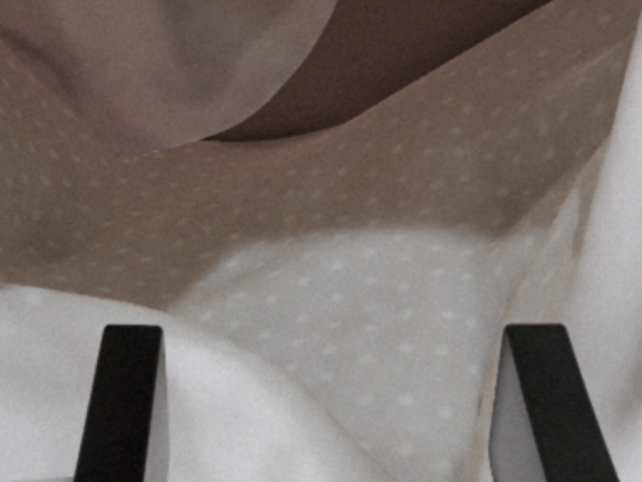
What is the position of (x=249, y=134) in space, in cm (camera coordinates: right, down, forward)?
(-3.6, -5.4, 60.2)

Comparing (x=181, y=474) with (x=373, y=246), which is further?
(x=373, y=246)

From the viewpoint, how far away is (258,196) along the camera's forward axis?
1.733 ft

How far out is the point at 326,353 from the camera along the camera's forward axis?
408mm

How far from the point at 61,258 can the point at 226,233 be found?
0.246 ft

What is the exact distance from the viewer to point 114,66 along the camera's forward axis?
0.428 meters

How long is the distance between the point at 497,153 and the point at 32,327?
223 millimetres

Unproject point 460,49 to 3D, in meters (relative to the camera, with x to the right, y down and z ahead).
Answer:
(0.066, -0.091, 0.569)

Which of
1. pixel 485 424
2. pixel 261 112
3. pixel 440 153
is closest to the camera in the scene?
pixel 485 424

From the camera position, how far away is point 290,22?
1.341 ft

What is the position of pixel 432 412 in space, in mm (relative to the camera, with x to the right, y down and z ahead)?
(36, 55, 378)

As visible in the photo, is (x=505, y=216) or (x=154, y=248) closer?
(x=505, y=216)

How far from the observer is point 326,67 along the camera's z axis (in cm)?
57.9

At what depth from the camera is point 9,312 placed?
0.319 metres

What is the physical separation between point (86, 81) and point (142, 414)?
1.078 feet

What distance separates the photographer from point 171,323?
328 mm

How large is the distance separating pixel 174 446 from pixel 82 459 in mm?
205

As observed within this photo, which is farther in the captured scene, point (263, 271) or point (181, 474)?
point (263, 271)

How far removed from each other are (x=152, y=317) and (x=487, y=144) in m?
0.198

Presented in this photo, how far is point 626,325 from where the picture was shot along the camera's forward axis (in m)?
0.238

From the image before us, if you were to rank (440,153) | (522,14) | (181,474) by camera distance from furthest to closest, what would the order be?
1. (522,14)
2. (440,153)
3. (181,474)

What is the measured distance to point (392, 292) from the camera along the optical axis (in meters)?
0.430

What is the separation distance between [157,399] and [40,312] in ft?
0.651
